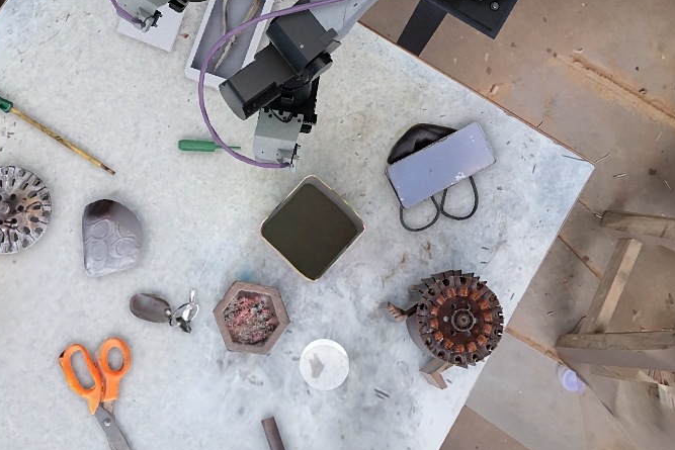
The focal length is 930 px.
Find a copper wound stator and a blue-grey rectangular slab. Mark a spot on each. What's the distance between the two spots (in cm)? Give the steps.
Copper wound stator: at (466, 320), depth ≈ 129.3 cm
Blue-grey rectangular slab: at (452, 158), depth ≈ 146.0 cm
Offset in the image plane ≈ 21.4 cm
Depth offset = 146.0 - 129.3 = 16.7 cm
Distance = √(offset in the image plane² + depth offset²) = √(21.4² + 16.7²) = 27.1 cm
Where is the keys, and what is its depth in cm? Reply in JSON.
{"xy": [152, 307], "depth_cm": 140.3}
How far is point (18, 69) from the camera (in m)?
1.490
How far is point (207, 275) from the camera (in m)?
1.428
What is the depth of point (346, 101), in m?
1.494
